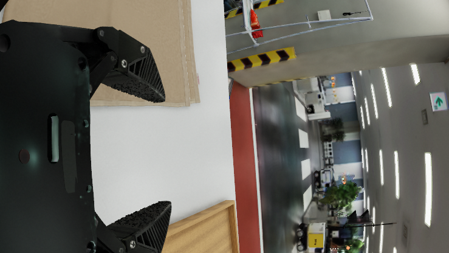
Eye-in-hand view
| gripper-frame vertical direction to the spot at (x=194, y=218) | Down |
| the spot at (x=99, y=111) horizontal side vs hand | Left |
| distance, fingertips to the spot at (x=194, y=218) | 26 cm |
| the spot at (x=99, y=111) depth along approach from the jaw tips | 5 cm |
